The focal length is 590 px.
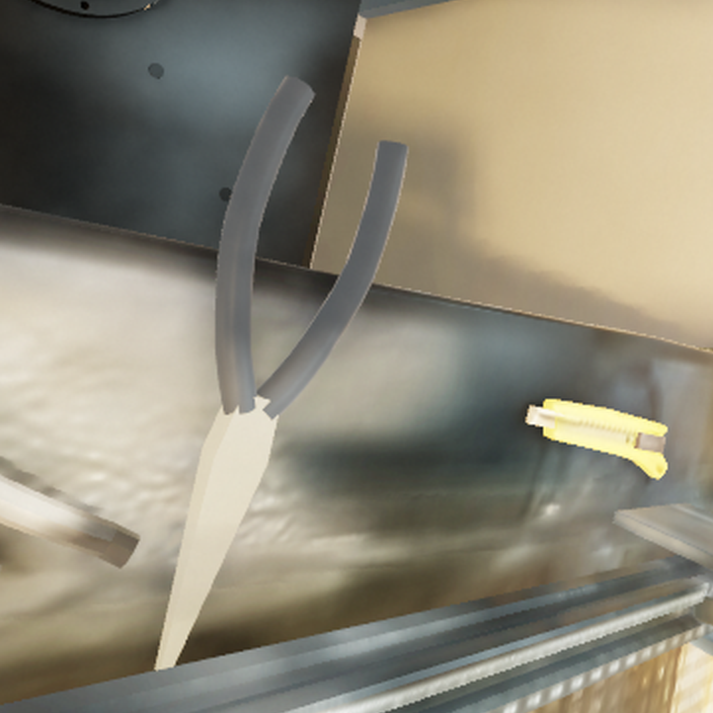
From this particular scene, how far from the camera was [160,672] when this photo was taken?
0.407 ft

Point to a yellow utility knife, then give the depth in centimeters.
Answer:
[633, 437], 29.5 centimeters

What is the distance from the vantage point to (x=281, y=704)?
0.12m

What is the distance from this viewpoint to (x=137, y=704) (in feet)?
0.39

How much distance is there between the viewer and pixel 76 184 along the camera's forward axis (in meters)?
0.48

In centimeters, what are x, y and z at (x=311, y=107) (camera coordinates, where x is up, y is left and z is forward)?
(27.1, 4.8, 58.2)

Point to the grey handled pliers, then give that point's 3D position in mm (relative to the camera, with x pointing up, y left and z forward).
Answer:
(251, 431), at (-16, 27, 164)

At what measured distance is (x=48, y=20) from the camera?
43.4cm

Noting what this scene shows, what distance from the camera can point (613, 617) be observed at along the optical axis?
0.19 m

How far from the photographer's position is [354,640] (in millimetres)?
148

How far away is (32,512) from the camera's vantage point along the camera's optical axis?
0.459ft

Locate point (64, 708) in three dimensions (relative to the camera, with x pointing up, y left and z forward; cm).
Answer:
(-5.4, 4.7, 11.1)
